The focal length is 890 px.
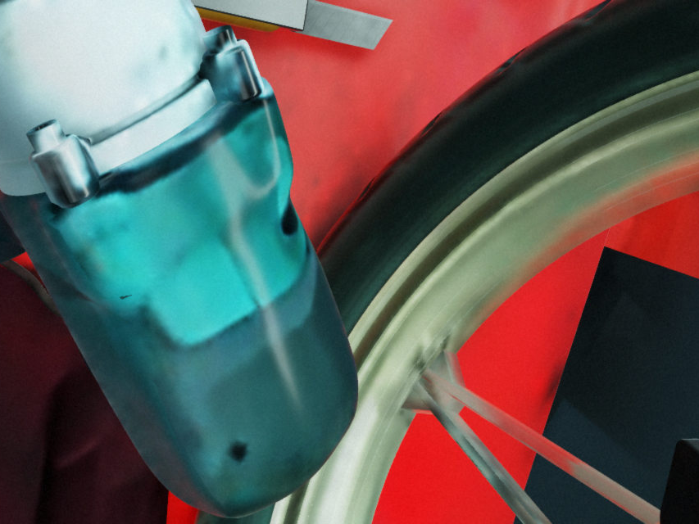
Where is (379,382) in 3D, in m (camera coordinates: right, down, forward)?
(0.015, 0.061, 0.445)

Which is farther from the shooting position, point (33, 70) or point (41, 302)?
point (41, 302)

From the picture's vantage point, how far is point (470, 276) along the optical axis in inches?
16.98

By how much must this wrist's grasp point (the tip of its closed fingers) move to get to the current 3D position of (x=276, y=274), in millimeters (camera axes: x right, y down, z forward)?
(-11, -25, 72)

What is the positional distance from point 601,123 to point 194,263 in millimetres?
266

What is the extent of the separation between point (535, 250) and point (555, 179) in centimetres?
3.6

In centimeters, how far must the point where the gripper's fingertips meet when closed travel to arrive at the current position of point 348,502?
34.5

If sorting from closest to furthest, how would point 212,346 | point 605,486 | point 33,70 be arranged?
point 33,70 < point 212,346 < point 605,486

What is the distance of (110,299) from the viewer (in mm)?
171

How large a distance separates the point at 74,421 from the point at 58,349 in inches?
1.57

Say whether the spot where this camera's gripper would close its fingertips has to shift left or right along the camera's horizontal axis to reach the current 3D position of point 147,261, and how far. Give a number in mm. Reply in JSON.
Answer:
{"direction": "left", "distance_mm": 35}

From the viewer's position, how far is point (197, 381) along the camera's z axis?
0.599 feet

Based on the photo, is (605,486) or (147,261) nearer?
(147,261)

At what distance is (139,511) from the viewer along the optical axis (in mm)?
447

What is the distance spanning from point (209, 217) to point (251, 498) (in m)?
0.067

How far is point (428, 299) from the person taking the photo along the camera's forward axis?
43.8 cm

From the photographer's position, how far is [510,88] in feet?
1.355

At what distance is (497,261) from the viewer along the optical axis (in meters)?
0.428

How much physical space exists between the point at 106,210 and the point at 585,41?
0.287 meters

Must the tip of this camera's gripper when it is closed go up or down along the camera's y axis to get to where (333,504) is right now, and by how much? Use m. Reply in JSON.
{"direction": "down", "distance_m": 0.094}

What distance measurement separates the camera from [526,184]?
0.411 m

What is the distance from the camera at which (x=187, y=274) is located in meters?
0.175

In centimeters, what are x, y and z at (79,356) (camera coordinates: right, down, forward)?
(-13.0, 4.5, 42.4)

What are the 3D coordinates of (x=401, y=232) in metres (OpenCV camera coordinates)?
(0.026, -0.014, 0.440)

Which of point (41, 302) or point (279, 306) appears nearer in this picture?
point (279, 306)

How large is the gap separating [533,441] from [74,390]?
21.9 centimetres

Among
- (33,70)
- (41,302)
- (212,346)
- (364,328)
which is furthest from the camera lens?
(364,328)
